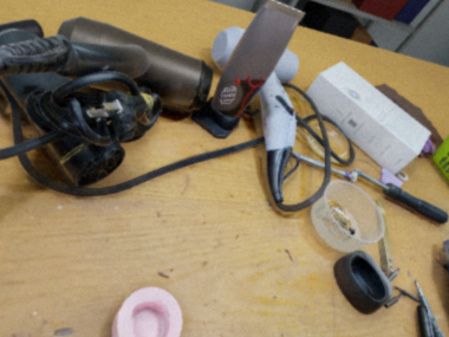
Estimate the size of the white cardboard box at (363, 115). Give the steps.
Real span ≈ 16.4 cm
Opposite edges: (316, 77), (416, 157)
Span in the image = √((416 - 316)² + (157 - 77)²) = 128 px
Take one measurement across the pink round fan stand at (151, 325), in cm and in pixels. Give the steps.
Real span ≈ 4.4 cm
Opposite edges: (112, 325), (181, 325)
Span in the image = 181 - 112 = 69 px
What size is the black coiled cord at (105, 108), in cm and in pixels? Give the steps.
Real span ≈ 11.9 cm
Opposite edges: (24, 108), (161, 108)
Span in the image = 161 - 24 = 137 px
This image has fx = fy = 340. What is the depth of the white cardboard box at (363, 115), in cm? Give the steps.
Distance = focal length × real span / span in the image = 340 × 16.4 / 128 = 43.6 cm
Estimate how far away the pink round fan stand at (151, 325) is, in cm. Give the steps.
Distance = focal length × real span / span in the image = 340 × 4.4 / 69 = 21.7 cm
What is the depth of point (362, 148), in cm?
47.3
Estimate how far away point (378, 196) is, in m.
0.420
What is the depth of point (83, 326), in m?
0.218
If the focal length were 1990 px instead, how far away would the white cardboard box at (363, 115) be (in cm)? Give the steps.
Distance = focal length × real span / span in the image = 1990 × 16.4 / 128 = 255.0 cm
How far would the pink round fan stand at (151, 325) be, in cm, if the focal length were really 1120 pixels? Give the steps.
Distance = focal length × real span / span in the image = 1120 × 4.4 / 69 = 71.4 cm
